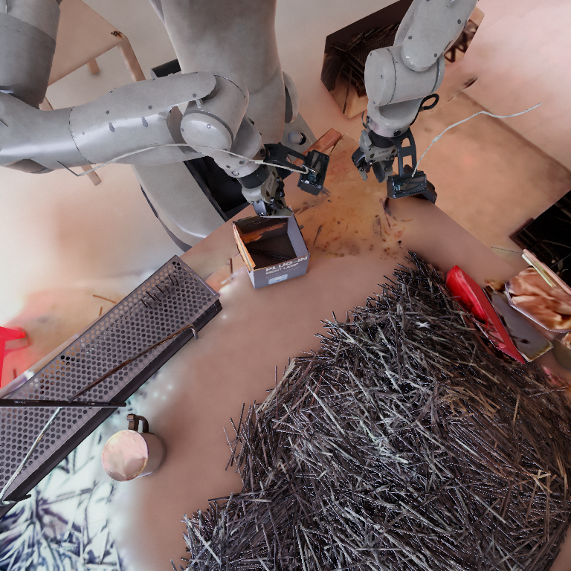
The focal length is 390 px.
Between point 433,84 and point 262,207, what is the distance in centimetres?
32.2

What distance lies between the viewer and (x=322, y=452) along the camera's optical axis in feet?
2.25

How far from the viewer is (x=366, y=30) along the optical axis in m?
1.72

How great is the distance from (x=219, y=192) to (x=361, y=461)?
96.9 cm

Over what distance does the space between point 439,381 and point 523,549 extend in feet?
1.06

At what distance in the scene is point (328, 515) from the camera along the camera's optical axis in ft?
2.33

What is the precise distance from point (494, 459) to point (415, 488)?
0.15 m

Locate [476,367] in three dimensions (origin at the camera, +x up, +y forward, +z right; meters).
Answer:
(-0.154, 0.732, 0.358)

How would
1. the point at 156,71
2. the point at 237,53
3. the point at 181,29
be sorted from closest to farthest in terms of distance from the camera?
1. the point at 181,29
2. the point at 237,53
3. the point at 156,71

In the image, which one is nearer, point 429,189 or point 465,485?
point 465,485

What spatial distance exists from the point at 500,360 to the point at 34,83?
1.00 meters

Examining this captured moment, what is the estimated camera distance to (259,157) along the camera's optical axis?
0.61 m

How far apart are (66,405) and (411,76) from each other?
0.70 metres

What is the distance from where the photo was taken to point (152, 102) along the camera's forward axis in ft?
1.68

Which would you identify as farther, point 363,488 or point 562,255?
point 562,255

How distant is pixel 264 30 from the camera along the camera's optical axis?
30.18 inches

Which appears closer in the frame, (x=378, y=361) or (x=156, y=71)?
(x=378, y=361)

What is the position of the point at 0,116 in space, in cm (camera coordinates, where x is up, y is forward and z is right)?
(23.1, 53.6, -39.0)

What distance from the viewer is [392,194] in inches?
27.09

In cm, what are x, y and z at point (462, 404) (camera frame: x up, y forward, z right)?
(-21.1, 69.4, 31.4)

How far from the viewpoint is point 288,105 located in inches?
39.97

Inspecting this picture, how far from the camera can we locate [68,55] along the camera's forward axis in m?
1.35

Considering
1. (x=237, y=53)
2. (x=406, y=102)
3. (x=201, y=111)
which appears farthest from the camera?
(x=237, y=53)
